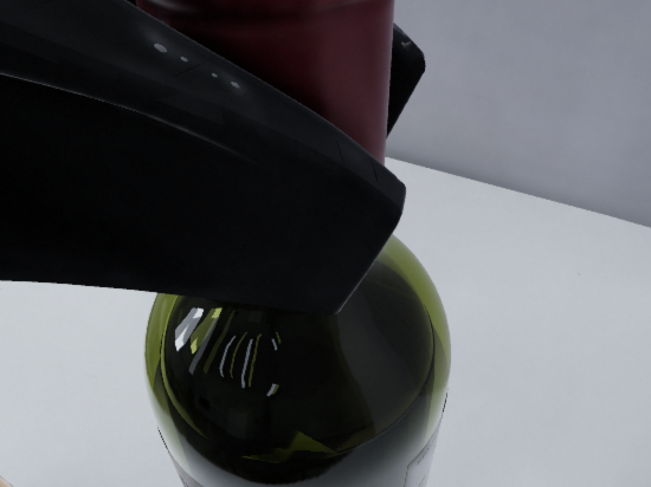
### Now find how far the surface at 561,450 is from the surface at 549,299.
~10.8 centimeters

### Compute the depth of the surface at 27,359 in camera coordinates.
It's roughly 36.3 centimeters from the lens.

### Estimate how far from the lens the surface at 159,268 is.
I'd say 6.8 centimeters.

### From this vantage point, how far off is the surface at 575,362?
About 32.6 centimeters.

